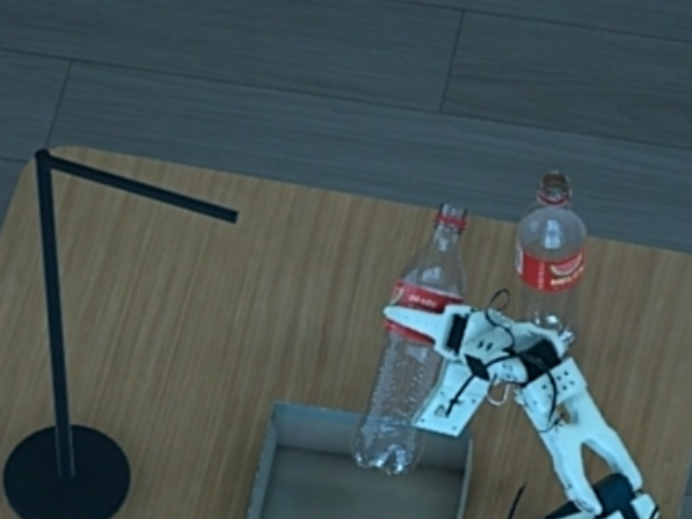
### For this image, is the camera closer to the spot at (381, 97) or not, when compared with the spot at (266, 469)?
A: Yes
B: No
B: No

### What's the depth to the spot at (80, 128)?
A: 5.9 m
B: 10.9 m
A: 5.9 m

### Let me know the depth of the clear bottle located at (544, 273).
A: 1.5 m
B: 2.2 m
C: 3.2 m
D: 4.6 m
D: 4.6 m

### Give me the depth of the spot at (457, 384).
A: 4.4 m
B: 2.8 m
A: 4.4 m

### From the camera, how far is the spot at (550, 22)?
A: 24.8 m
B: 12.2 m
C: 6.0 m
D: 50.4 m
C: 6.0 m

### Say the depth of the spot at (583, 368).
A: 4.7 m
B: 7.5 m
C: 11.9 m
D: 3.0 m
A: 4.7 m

### i need the depth for the spot at (177, 379)
A: 4.7 m
B: 8.2 m
A: 4.7 m

